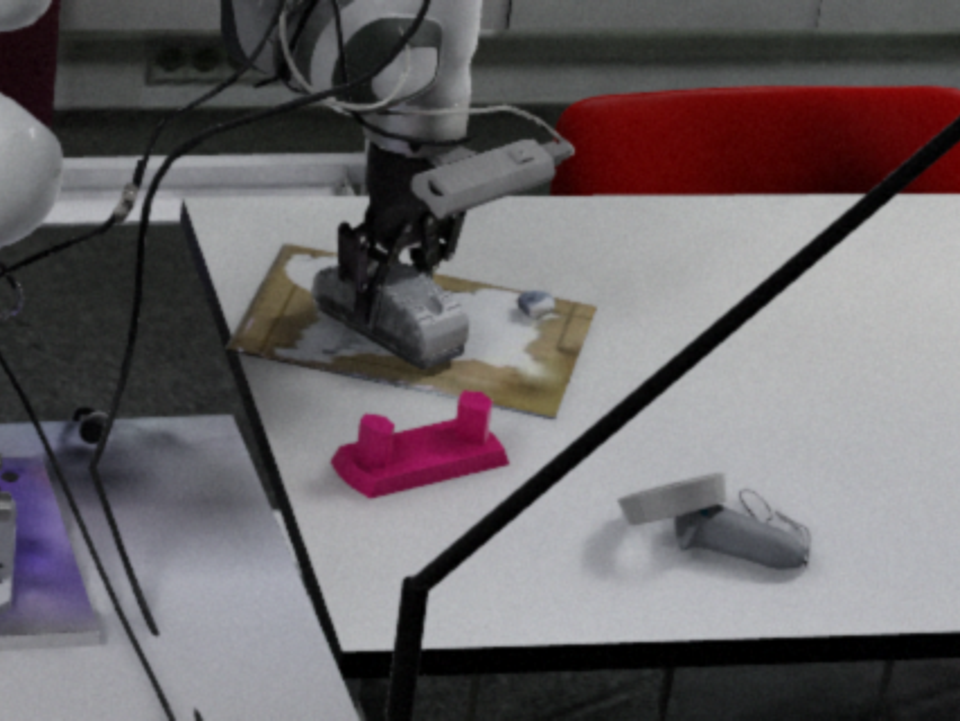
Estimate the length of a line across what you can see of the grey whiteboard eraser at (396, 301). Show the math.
Real span ~ 7.5 cm
Opposite edges: (372, 342), (416, 268)
Span in pixels = sqrt((416 - 372)**2 + (342 - 268)**2) = 86 px
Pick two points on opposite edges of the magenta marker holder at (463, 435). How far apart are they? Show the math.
Real span ~ 13.5 cm
Opposite edges: (331, 465), (488, 426)
Span in pixels = sqrt((488 - 331)**2 + (465 - 426)**2) = 162 px
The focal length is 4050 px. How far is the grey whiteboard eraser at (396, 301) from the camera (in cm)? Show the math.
Depth = focal length * real span / span in pixels = 4050 * 7.5 / 86 = 353.2 cm
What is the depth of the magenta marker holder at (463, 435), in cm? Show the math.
Depth = focal length * real span / span in pixels = 4050 * 13.5 / 162 = 337.5 cm
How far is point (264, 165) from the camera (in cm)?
391.0
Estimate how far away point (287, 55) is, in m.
3.168
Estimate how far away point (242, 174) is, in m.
3.904
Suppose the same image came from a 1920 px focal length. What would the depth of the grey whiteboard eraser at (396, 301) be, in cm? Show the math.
Depth = focal length * real span / span in pixels = 1920 * 7.5 / 86 = 167.4 cm
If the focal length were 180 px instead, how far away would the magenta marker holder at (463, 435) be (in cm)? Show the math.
Depth = focal length * real span / span in pixels = 180 * 13.5 / 162 = 15.0 cm
